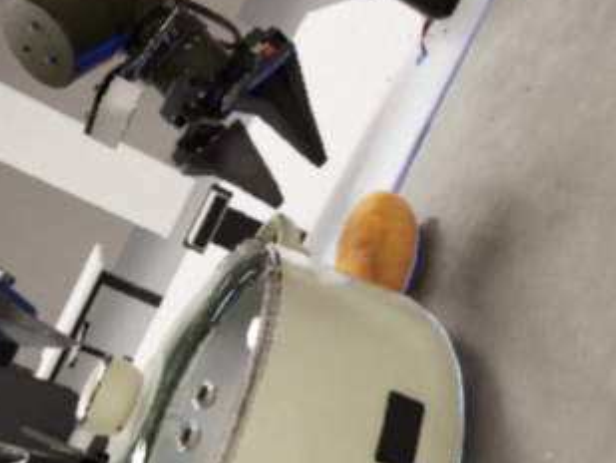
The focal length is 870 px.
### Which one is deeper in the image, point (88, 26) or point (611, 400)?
point (88, 26)

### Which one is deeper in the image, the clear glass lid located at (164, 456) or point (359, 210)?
point (359, 210)

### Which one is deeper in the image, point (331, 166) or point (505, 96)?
point (331, 166)

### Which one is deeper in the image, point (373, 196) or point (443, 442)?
point (373, 196)

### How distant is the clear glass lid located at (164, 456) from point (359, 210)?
27.3 centimetres

